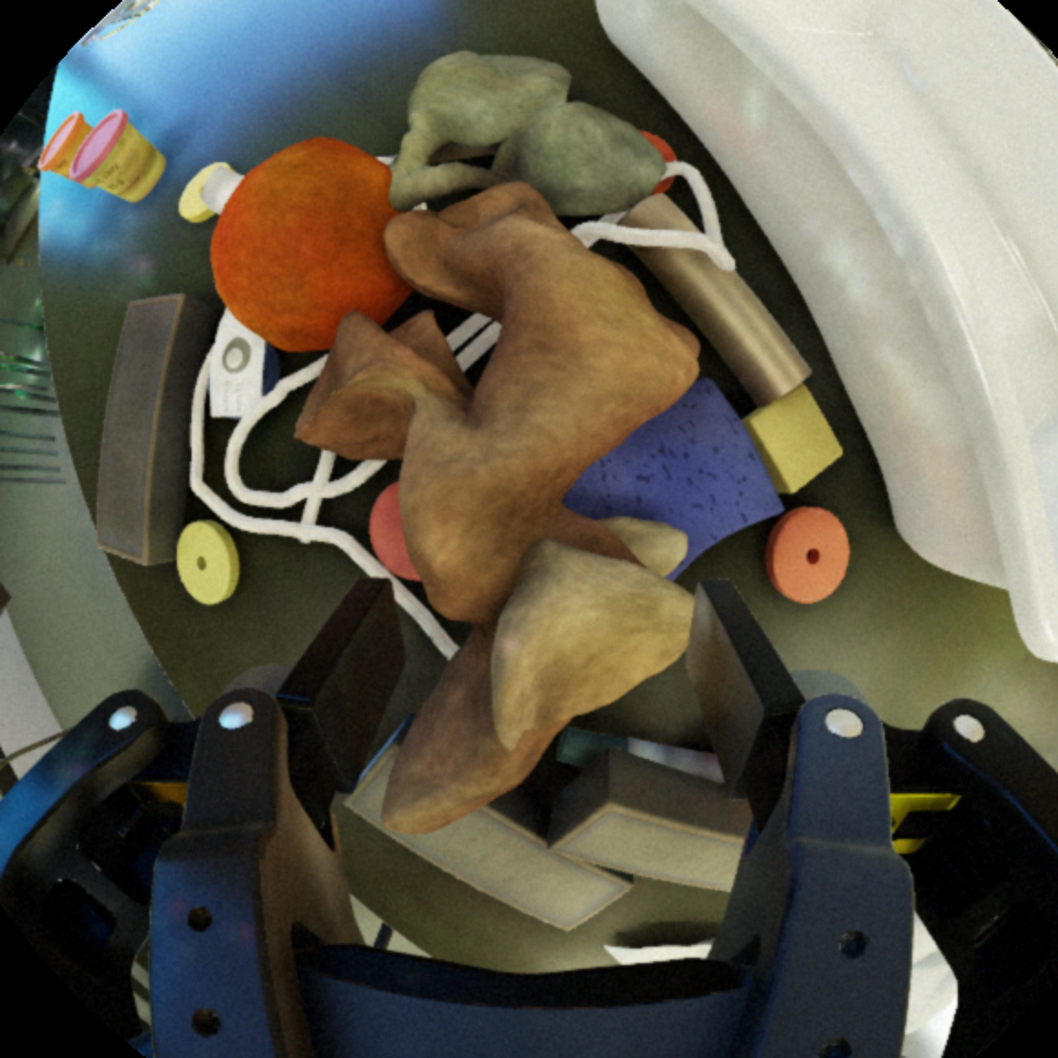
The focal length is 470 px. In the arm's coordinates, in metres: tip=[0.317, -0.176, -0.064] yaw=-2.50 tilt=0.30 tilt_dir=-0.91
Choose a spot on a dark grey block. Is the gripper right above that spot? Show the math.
Dark grey block: at (163, 327)
Spot straight below the gripper: (546, 596)
Gap right in the picture ≈ -0.179 m
Gap up in the picture ≈ 0.103 m
Picture right, in the arm's axes = (cos(yaw), sin(yaw)) = (cos(-2.50), sin(-2.50)) = (-0.801, -0.598)
Picture up, in the arm's axes = (-sin(yaw), cos(yaw)) = (0.598, -0.801)
Move = gap right × picture right + gap up × picture up = -0.179 × (-0.801, -0.598) + 0.103 × (0.598, -0.801) = (0.205, 0.025) m
Goal = tip + move = (0.317, -0.176) + (0.205, 0.025) = (0.522, -0.151) m
Distance to move = √(0.205² + 0.025²) = 0.207 m
Lined up (within 0.02 m)? 0.207 ≥ 0.02, so no
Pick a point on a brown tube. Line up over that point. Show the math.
Brown tube: at (745, 351)
Spot straight below the gripper: (546, 596)
Gap right in the picture ≈ 0.070 m
Gap up in the picture ≈ 0.075 m
Picture right, in the arm's axes = (cos(yaw), sin(yaw)) = (cos(-2.50), sin(-2.50)) = (-0.801, -0.598)
Picture up, in the arm's axes = (-sin(yaw), cos(yaw)) = (0.598, -0.801)
Move = gap right × picture right + gap up × picture up = 0.070 × (-0.801, -0.598) + 0.075 × (0.598, -0.801) = (-0.011, -0.102) m
Goal = tip + move = (0.317, -0.176) + (-0.011, -0.102) = (0.306, -0.278) m
Distance to move = √((-0.011)² + (-0.102)²) = 0.103 m
Lined up before moving (within 0.02 m)? 0.103 ≥ 0.02, so no
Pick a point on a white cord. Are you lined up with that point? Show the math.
White cord: at (312, 493)
Spot straight below the gripper: (546, 596)
Gap right in the picture ≈ -0.096 m
Gap up in the picture ≈ 0.025 m
Picture right, in the arm's axes = (cos(yaw), sin(yaw)) = (cos(-2.50), sin(-2.50)) = (-0.801, -0.598)
Picture up, in the arm's axes = (-sin(yaw), cos(yaw)) = (0.598, -0.801)
Move = gap right × picture right + gap up × picture up = -0.096 × (-0.801, -0.598) + 0.025 × (0.598, -0.801) = (0.092, 0.037) m
Goal = tip + move = (0.317, -0.176) + (0.092, 0.037) = (0.409, -0.139) m
Distance to move = √(0.092² + 0.037²) = 0.099 m
Lined up (within 0.02 m)? 0.099 ≥ 0.02, so no
